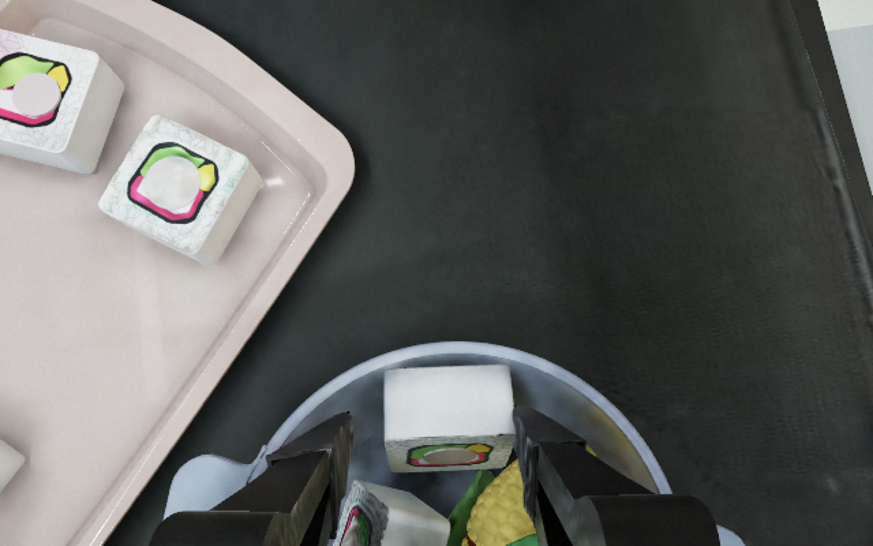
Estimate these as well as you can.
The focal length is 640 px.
<question>camera to the white sushi slice located at (450, 401) distance pls
(in centimetres)</question>
<answer>18.0</answer>
<question>Is the white sushi slice located at (450, 401)'s width bigger than 5 centimeters? True or false?</question>
<answer>False.</answer>
